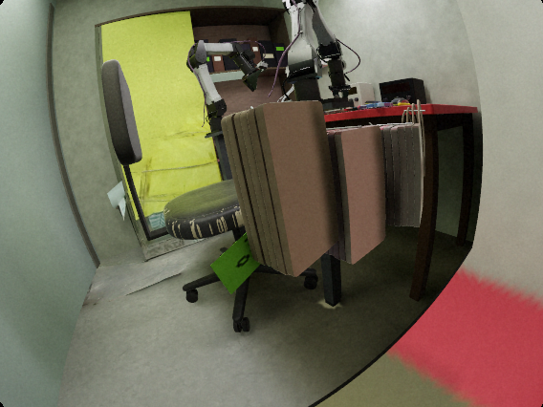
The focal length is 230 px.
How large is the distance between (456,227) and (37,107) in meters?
2.302

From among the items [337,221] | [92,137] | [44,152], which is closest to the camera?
[337,221]

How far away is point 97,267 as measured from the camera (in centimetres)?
124.0

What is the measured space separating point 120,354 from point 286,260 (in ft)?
2.617

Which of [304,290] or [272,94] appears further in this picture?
[272,94]

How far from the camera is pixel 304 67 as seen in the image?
19.42 inches

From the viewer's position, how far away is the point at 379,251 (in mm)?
940

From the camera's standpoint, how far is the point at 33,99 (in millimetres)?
702

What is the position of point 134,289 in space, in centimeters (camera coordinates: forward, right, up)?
(97.3, -69.1, -43.5)

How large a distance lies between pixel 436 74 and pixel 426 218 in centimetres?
68.4

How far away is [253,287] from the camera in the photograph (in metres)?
0.896

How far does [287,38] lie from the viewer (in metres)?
1.431

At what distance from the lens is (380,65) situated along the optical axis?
941 mm

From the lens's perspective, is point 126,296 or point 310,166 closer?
point 310,166

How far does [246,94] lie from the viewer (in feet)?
5.324

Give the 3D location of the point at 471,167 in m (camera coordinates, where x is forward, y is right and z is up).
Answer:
(0.667, 0.788, 0.141)

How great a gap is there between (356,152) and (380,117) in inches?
15.81

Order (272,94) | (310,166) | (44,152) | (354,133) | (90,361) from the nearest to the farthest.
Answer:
(310,166) → (354,133) → (90,361) → (44,152) → (272,94)

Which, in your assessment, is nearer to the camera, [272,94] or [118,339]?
[118,339]

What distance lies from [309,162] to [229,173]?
88.4 cm

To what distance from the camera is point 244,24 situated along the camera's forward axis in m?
1.460

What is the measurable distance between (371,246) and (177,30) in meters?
1.537

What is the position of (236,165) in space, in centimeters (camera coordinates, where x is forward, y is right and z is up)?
(24.8, -3.8, 4.1)
